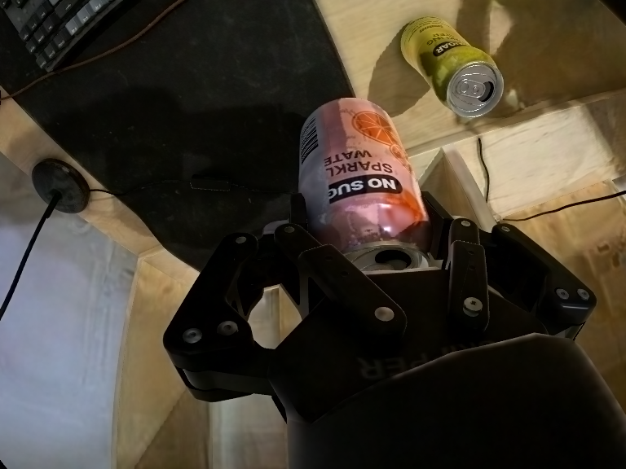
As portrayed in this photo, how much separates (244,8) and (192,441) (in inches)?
28.26

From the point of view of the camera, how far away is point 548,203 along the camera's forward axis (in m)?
0.489

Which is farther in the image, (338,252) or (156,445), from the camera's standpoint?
(156,445)

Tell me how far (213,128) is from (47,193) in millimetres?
327

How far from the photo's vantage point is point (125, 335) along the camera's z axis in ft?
1.537

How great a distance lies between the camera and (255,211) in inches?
18.21

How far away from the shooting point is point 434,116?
36.4 cm

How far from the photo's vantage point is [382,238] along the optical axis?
0.396 ft

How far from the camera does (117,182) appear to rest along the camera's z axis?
412 millimetres

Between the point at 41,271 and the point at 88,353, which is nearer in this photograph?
the point at 41,271

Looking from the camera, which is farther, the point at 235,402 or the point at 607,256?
the point at 235,402

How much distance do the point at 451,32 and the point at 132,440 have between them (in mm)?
708

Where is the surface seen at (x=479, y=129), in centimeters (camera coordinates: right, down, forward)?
(23.2, -14.6, 37.0)

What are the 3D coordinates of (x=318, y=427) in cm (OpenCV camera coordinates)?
(0.1, 3.2, 4.5)

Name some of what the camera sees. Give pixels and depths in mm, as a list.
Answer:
- cord switch [209, 181]: 409 mm
- black desk lamp [68, 184]: 379 mm
- yellow can [460, 90]: 209 mm

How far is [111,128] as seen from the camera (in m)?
0.333

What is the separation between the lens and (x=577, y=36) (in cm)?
23.7

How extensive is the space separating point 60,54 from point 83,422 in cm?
84.1
